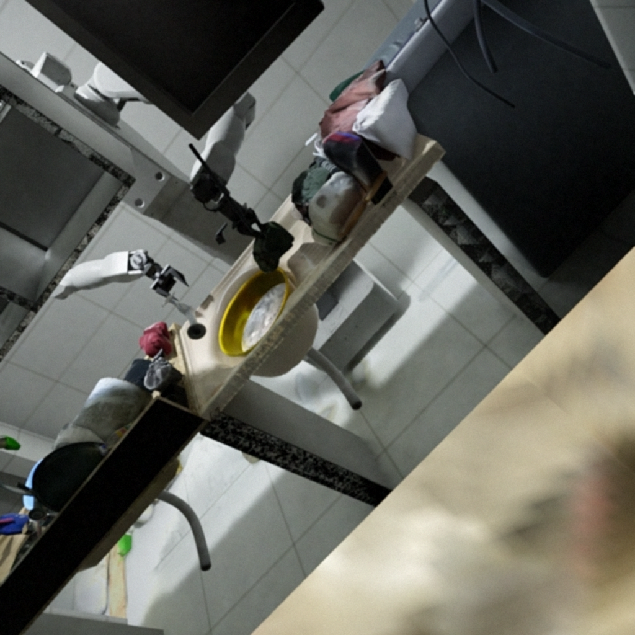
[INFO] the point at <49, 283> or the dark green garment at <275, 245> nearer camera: point at <49, 283>
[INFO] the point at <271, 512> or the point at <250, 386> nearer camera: point at <250, 386>
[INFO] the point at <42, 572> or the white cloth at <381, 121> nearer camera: white cloth at <381, 121>
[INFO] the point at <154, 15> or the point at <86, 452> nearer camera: point at <154, 15>
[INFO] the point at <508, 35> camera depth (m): 1.4
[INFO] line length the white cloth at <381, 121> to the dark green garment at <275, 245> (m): 0.5
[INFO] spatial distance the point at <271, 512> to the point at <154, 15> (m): 2.1
